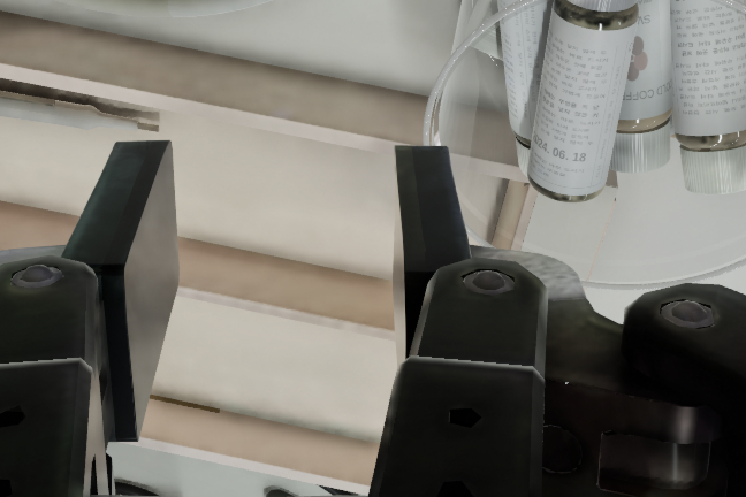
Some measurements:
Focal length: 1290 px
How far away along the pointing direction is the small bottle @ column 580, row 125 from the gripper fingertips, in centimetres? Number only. 18.5
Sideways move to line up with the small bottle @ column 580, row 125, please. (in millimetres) 75 right
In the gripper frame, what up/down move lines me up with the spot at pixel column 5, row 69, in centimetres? 6.7 down
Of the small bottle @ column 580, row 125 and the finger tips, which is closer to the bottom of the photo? the finger tips
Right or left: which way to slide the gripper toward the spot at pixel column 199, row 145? left
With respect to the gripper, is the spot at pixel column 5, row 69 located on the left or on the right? left
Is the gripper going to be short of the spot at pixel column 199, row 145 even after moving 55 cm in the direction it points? no
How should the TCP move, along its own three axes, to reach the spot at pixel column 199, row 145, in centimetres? 4.5 left, 10.6 down, 28.9 forward
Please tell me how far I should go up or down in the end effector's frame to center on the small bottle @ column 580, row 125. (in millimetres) 59 down
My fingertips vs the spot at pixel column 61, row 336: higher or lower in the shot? higher
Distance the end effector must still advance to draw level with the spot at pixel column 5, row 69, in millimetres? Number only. 260
